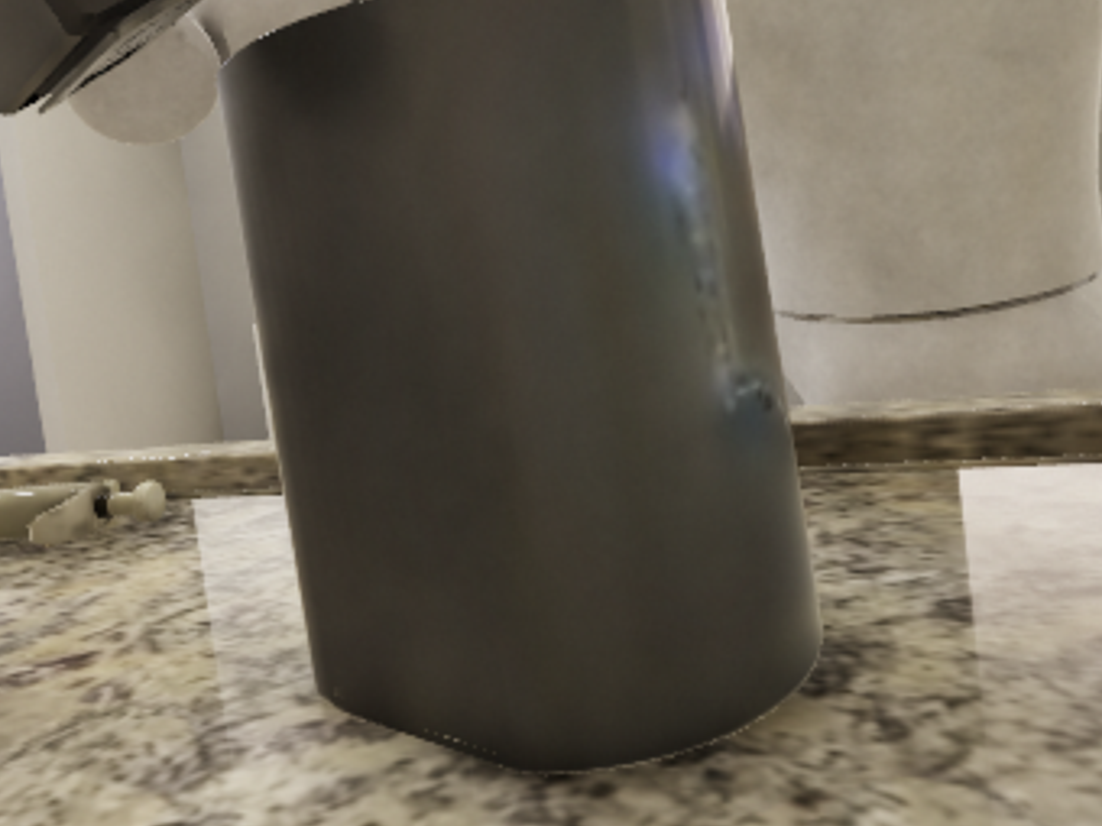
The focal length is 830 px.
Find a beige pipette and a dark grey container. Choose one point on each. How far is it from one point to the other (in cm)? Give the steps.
Beige pipette: pixel (8, 523), depth ≈ 39.5 cm
Dark grey container: pixel (614, 455), depth ≈ 16.3 cm
Offset in the image plane ≈ 26.2 cm
Depth offset = 39.5 - 16.3 = 23.2 cm
Straight-line distance = sqrt(offset in the image plane^2 + depth offset^2) = sqrt(26.2^2 + 23.2^2) = 35.0 cm
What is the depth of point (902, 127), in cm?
48.6
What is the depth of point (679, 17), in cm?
17.3
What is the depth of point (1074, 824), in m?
0.136
